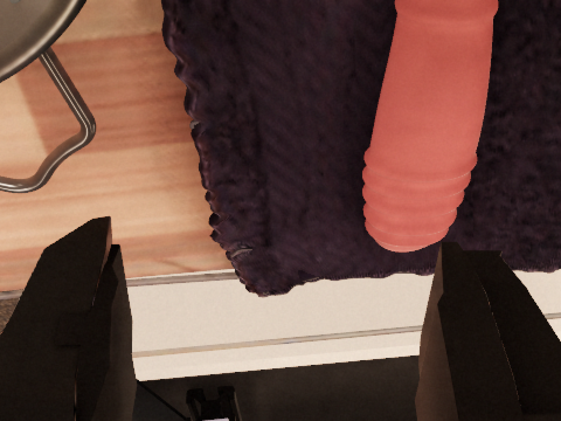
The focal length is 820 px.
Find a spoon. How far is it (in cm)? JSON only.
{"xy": [414, 96], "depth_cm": 15.6}
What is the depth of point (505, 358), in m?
0.102
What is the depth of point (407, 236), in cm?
18.2
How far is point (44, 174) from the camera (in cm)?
15.5
